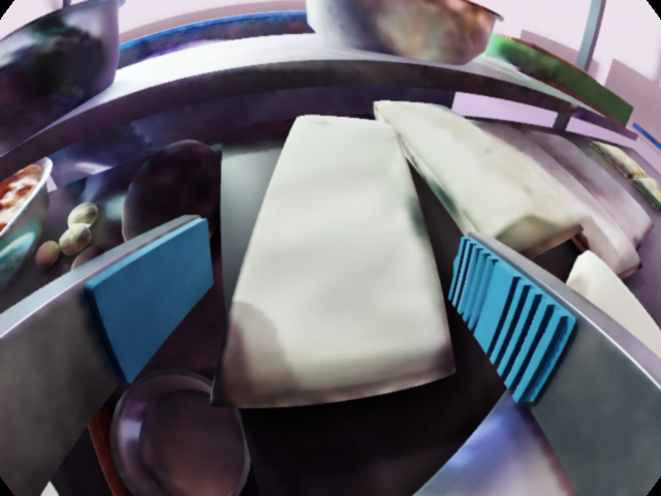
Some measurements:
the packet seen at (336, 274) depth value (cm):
8.5
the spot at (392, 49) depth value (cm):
22.2
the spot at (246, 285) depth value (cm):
8.2
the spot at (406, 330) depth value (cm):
7.4
